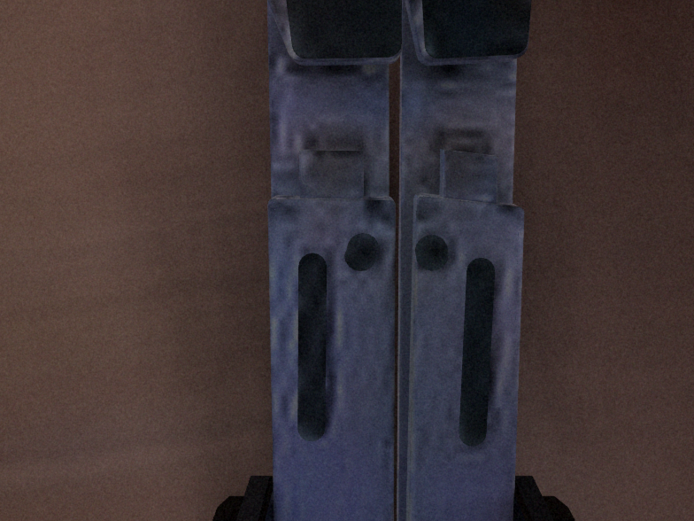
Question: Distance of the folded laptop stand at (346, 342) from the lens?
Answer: 158 mm

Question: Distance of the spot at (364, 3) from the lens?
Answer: 142 mm

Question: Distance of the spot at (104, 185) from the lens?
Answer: 224 mm

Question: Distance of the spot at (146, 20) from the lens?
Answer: 216 mm

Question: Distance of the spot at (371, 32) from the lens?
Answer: 143 mm

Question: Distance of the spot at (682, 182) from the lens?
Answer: 218 mm

